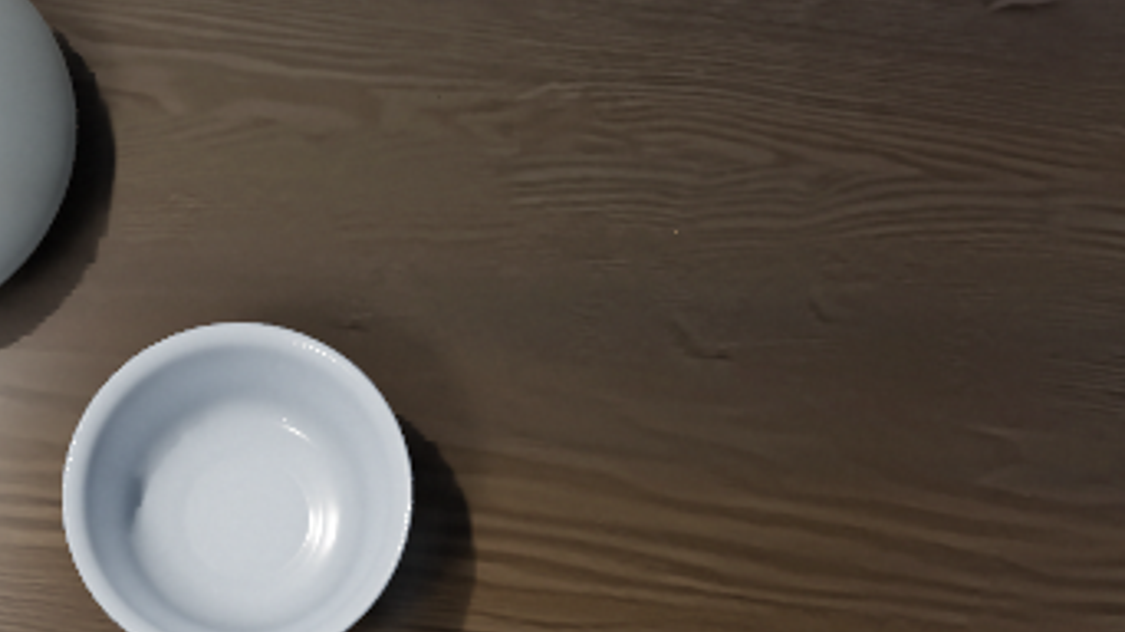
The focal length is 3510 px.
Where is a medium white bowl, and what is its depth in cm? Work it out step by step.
Position in the image: (235, 525)
Opposite edges: (63, 495), (413, 495)
Apparent size = 413 - 63 = 350 px
Real size ≈ 11.9 cm
Distance from the camera = focal length × real size / apparent size = 3510 × 11.9 / 350 = 119.3 cm
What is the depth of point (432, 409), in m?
1.240
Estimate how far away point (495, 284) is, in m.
1.246
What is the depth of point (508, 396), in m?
1.240
